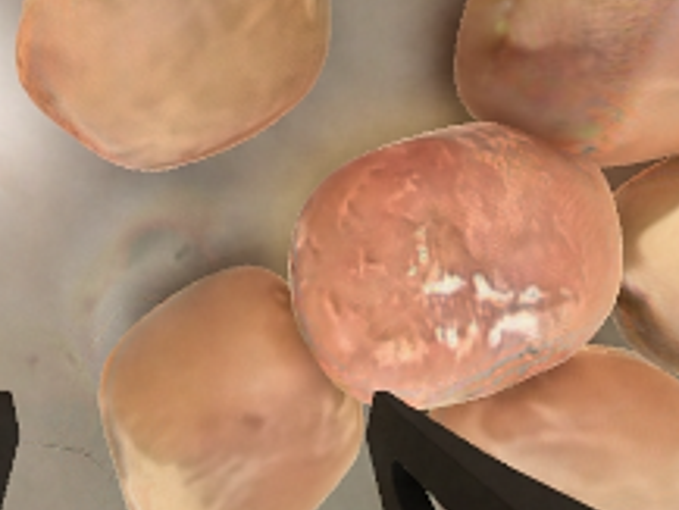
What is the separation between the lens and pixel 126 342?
9.10 inches

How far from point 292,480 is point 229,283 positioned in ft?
0.324

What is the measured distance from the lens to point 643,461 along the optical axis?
10.56 inches

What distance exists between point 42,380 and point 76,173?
0.471 ft

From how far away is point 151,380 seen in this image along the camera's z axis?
213 mm

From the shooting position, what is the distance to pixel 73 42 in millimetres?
136

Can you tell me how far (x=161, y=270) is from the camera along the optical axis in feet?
0.886

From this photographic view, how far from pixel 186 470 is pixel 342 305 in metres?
0.100

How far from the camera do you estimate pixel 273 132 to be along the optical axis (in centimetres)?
25.7

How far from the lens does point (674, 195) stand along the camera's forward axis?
27.6cm

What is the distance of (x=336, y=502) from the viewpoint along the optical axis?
1.274 feet

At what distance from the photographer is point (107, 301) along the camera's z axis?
0.268 meters

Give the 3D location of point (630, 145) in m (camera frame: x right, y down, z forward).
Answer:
(0.106, -0.044, 0.246)

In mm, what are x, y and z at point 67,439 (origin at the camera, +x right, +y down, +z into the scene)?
(-194, 130, 302)

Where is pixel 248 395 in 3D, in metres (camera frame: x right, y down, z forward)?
(-0.046, 0.062, 0.213)
